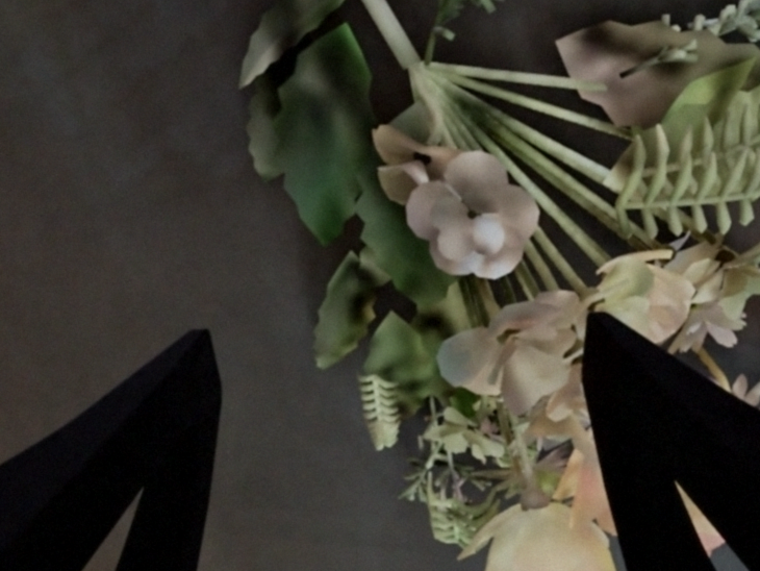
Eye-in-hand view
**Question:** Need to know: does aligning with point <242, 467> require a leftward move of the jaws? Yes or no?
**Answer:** Yes

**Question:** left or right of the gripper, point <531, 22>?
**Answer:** Right

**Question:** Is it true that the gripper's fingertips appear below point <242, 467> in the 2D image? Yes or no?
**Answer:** No

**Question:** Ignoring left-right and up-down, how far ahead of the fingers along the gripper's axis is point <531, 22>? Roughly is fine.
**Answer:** 0.11 m

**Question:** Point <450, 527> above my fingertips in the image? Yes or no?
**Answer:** No

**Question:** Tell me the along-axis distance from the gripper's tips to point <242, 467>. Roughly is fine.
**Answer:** 0.15 m

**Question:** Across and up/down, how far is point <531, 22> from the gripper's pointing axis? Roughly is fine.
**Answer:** 0.04 m right, 0.02 m up

